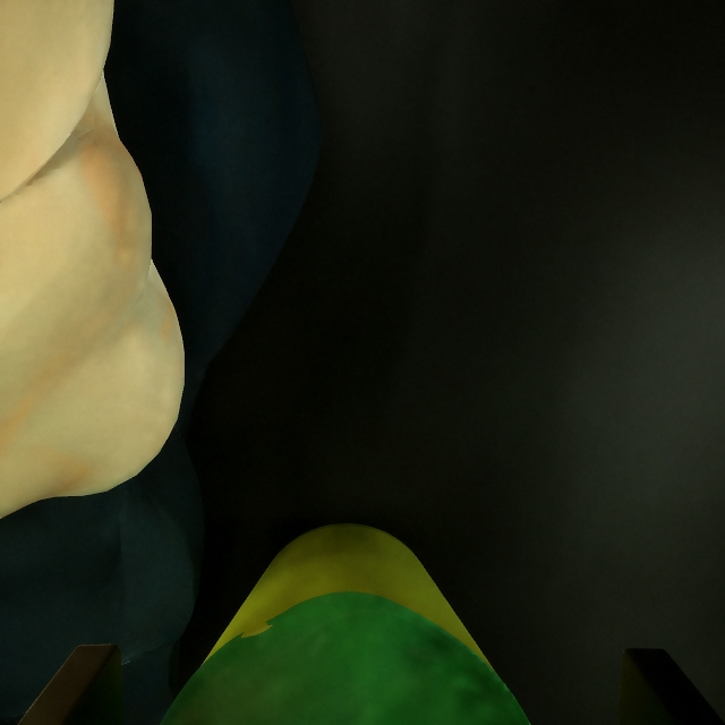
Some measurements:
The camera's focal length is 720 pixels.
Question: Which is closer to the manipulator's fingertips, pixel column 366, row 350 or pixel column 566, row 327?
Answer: pixel column 366, row 350

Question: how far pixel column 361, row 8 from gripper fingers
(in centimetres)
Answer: approximately 17.0 cm

